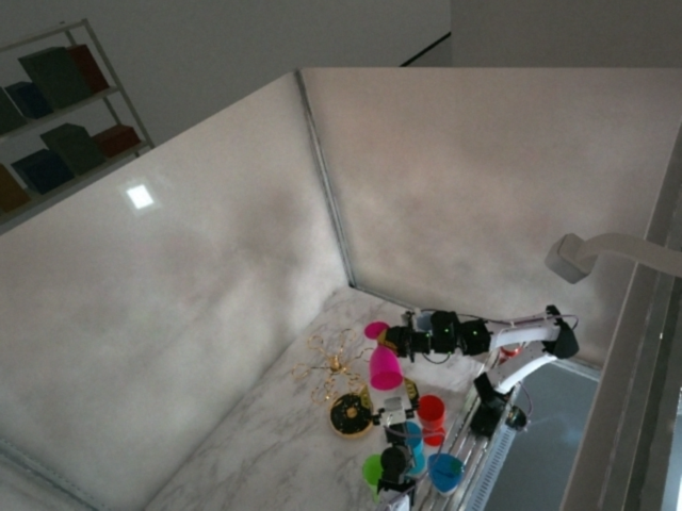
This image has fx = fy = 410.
Who is nearer to the camera, the pink wine glass @ (387,365) or the gold wine glass rack @ (346,421)? The pink wine glass
depth of the point at (190,400) 1.34 m
Along the viewing direction, how far away is the point at (455,356)? 1.50 m
